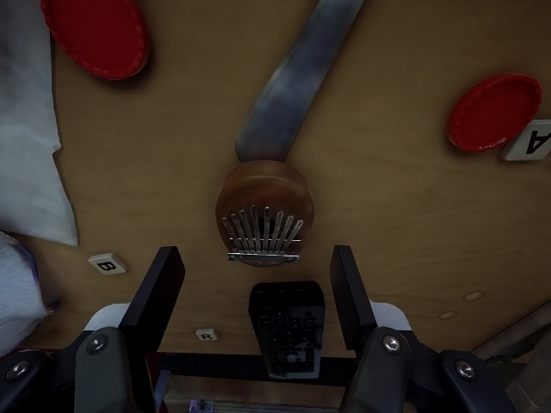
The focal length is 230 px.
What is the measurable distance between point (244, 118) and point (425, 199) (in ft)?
0.358

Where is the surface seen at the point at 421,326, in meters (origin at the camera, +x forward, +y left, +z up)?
(0.233, -0.146, -0.120)

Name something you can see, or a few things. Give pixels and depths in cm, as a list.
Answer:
- letter tile [116,265]: 16.5 cm
- metal utensil [287,85]: 9.2 cm
- red disc [490,120]: 10.0 cm
- black remote control [291,340]: 19.0 cm
- kalimba [257,198]: 10.8 cm

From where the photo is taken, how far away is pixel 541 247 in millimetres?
158

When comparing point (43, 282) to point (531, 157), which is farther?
point (43, 282)

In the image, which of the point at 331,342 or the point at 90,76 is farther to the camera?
the point at 331,342

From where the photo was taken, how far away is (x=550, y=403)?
0.208m

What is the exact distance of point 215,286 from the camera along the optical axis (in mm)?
190

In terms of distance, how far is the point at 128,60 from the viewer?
0.284 feet

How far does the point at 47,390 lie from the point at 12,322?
17.3 cm

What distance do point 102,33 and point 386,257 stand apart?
189mm

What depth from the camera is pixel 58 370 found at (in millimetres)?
69

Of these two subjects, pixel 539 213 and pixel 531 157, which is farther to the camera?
pixel 539 213

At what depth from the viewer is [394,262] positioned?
6.66 inches

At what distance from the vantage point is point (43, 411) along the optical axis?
0.070 meters

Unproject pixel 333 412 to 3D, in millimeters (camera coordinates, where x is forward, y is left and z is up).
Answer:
(414, -103, -367)

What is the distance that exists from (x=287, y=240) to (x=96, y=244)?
0.436 feet

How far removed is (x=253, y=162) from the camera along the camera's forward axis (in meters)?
0.111
